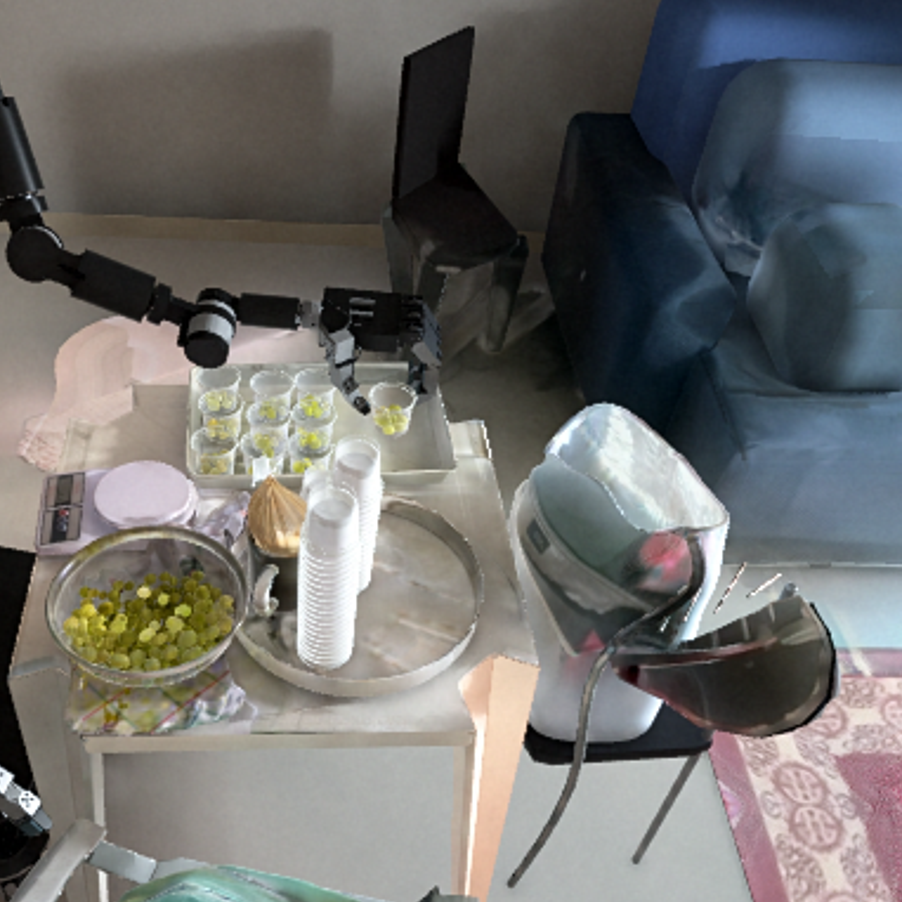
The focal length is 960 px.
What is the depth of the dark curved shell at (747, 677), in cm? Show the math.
Real span ≈ 21.9 cm
Endpoints: (668, 705), (835, 648)
Span in pixels = √((835 − 668)² + (705 − 648)²) = 176 px
Depth = focal length × real span ÷ span in pixels = 960 × 21.9 ÷ 176 = 119.5 cm
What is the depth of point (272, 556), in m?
1.275
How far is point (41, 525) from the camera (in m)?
1.435
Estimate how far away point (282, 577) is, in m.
1.304
